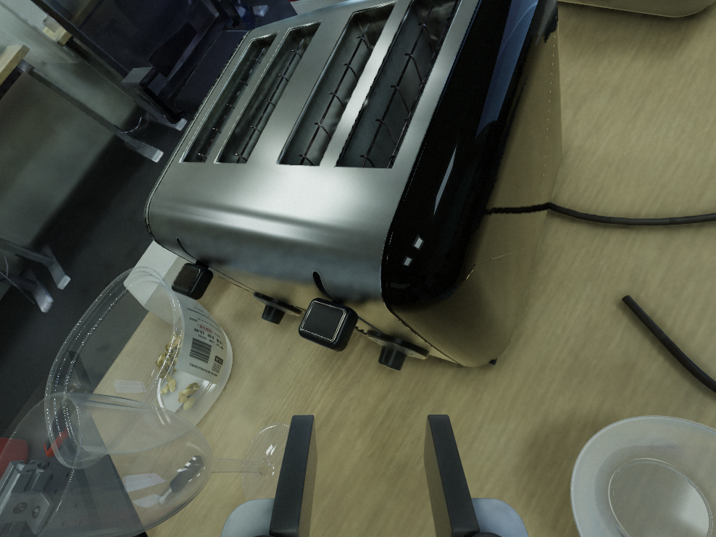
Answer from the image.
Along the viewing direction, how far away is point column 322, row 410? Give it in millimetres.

Approximately 361 millimetres.

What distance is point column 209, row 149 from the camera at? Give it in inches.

It's roughly 13 inches from the lens.

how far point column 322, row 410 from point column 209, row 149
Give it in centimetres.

approx 26 centimetres

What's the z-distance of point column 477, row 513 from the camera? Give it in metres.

Close to 0.09 metres.

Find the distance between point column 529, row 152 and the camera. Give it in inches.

I'd say 9 inches.

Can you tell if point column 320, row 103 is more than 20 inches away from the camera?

No

